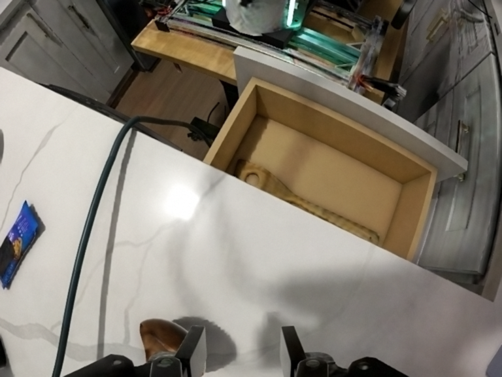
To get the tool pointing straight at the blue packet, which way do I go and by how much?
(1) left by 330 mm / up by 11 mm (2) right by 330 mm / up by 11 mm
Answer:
1
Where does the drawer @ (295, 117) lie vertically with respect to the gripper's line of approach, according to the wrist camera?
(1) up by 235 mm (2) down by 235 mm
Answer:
1
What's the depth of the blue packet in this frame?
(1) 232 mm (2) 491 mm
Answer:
1
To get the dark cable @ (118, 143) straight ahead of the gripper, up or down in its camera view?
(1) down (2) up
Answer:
2
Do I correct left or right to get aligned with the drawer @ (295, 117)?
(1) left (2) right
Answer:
2
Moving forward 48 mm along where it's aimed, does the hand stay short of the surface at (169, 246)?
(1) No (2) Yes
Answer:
2
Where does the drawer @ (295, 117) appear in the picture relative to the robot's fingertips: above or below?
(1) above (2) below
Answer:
1
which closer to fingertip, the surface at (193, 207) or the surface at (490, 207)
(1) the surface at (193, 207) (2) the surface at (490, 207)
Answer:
1
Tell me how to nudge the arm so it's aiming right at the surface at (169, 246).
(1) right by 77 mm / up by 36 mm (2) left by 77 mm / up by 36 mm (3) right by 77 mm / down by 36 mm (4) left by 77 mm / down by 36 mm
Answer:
2
